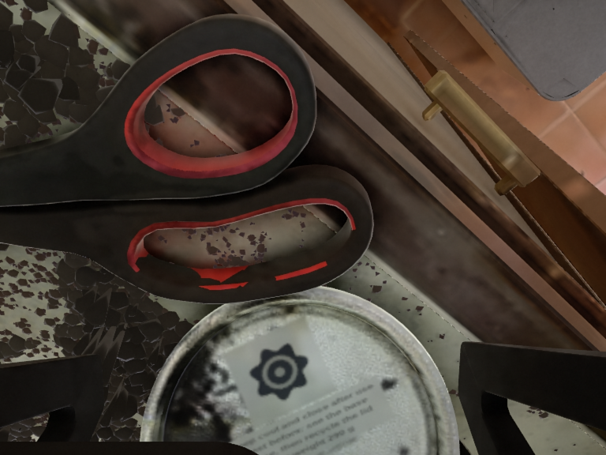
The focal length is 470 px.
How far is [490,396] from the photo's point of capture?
0.103 metres

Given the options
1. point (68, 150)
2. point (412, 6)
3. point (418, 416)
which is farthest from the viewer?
point (412, 6)

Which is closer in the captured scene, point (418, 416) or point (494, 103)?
point (418, 416)

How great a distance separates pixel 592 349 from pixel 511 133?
31.7 centimetres

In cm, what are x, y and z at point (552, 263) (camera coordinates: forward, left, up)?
(22.0, -11.6, -1.7)

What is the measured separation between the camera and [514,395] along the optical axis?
0.289ft

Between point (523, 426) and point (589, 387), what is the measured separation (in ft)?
0.445

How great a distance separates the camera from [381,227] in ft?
0.447

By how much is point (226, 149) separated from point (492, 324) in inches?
4.03

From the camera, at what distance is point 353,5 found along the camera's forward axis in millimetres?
944

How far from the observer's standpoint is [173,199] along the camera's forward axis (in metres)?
0.122

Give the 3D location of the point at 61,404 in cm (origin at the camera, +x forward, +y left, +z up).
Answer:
(9.7, 5.0, -3.7)

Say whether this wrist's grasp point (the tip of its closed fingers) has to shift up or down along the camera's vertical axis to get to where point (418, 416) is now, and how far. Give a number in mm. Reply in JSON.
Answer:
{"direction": "down", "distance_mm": 20}

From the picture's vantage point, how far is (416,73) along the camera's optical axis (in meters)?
1.012

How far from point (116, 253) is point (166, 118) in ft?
0.128

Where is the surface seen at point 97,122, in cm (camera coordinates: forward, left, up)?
(11.0, 4.8, 2.4)

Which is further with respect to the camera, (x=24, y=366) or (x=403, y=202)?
(x=403, y=202)

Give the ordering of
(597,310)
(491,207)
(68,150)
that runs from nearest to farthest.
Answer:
(68,150)
(491,207)
(597,310)

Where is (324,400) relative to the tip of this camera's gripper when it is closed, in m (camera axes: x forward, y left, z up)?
(0.024, -0.012, -0.016)

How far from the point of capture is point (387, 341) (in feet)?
0.470

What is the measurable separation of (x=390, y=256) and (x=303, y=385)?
0.047m

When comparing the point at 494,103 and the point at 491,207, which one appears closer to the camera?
the point at 491,207

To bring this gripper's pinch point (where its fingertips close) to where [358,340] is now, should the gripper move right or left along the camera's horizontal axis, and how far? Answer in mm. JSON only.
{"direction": "right", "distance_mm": 22}

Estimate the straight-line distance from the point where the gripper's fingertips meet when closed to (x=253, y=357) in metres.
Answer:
0.027

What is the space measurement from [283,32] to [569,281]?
0.626 feet

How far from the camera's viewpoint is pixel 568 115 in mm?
1057

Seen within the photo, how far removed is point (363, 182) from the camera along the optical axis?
129 millimetres
